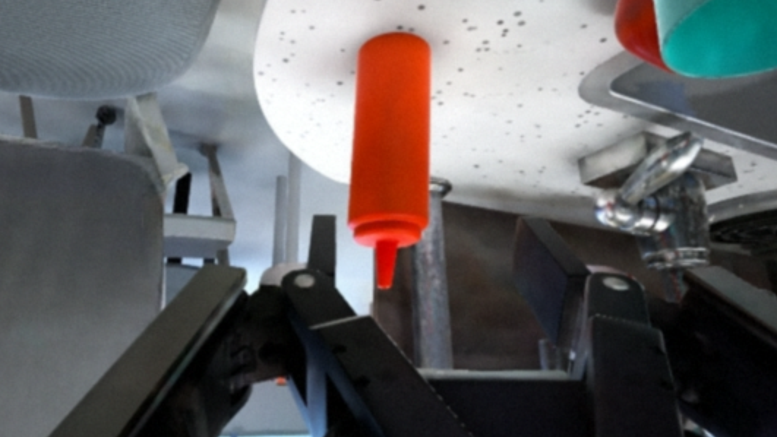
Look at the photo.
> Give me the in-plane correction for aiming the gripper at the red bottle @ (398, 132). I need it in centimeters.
Left: 0.2 centimetres, then up: 1.5 centimetres.
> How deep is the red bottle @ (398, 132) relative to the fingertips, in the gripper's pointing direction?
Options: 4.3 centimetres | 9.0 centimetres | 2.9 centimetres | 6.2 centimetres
6.2 centimetres
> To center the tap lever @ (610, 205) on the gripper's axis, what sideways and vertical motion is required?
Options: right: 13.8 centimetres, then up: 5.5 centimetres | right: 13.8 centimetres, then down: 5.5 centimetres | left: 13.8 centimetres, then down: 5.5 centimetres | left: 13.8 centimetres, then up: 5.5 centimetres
right: 13.8 centimetres, then down: 5.5 centimetres
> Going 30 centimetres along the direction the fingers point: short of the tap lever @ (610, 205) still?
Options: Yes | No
No
